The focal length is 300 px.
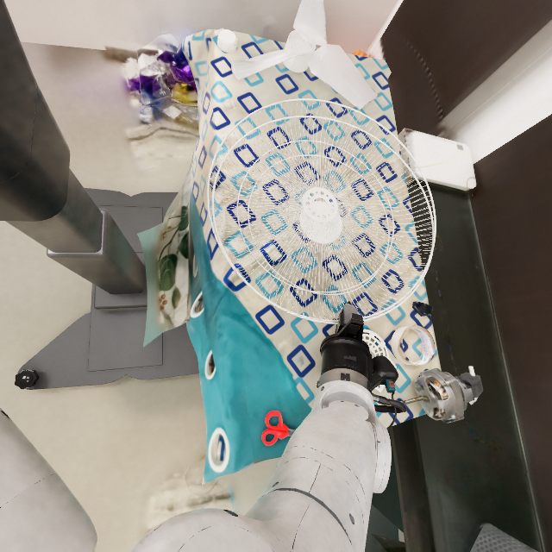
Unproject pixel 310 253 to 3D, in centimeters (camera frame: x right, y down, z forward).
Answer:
(6.9, -4.7, 61.6)

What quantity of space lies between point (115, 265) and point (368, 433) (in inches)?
27.38

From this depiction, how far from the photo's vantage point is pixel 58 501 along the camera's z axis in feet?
0.35

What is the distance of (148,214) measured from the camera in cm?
128.6

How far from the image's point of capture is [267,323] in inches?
23.24

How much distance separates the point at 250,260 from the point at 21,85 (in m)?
0.40

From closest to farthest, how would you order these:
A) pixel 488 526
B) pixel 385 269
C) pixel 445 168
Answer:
pixel 385 269 → pixel 488 526 → pixel 445 168

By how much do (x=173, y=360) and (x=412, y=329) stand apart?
0.90 meters

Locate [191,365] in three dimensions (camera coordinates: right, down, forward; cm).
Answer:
(-33.7, 35.4, 119.9)

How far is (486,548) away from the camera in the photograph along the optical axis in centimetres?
69.9

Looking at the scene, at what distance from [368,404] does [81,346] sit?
1109 mm

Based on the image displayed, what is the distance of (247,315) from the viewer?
584 millimetres

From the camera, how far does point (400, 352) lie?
0.62 metres

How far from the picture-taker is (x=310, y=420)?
0.31 m

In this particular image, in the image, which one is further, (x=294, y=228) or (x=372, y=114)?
(x=372, y=114)

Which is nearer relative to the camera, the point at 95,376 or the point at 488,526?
the point at 488,526

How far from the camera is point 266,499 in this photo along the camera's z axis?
0.21 metres
